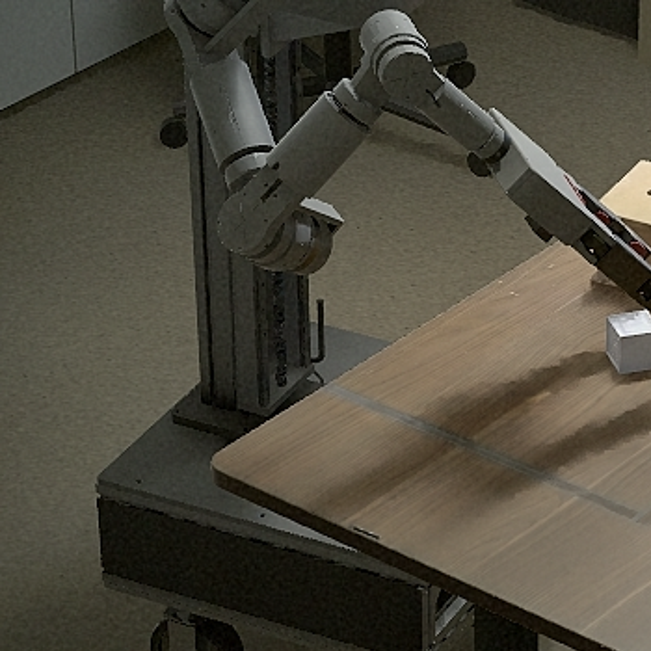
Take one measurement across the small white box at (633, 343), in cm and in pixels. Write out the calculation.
True size ≈ 7.4 cm
Opposite edges: (633, 312), (633, 371)
Apparent size = 371 - 312 = 59 px
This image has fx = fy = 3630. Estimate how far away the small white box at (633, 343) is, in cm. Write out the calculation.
Depth = focal length * true size / apparent size = 3630 * 7.4 / 59 = 455.3 cm
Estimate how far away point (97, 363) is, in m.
6.139
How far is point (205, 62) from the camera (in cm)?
437.7
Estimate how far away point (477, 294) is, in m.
4.615
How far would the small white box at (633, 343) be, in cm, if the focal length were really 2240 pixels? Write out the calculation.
Depth = focal length * true size / apparent size = 2240 * 7.4 / 59 = 280.9 cm
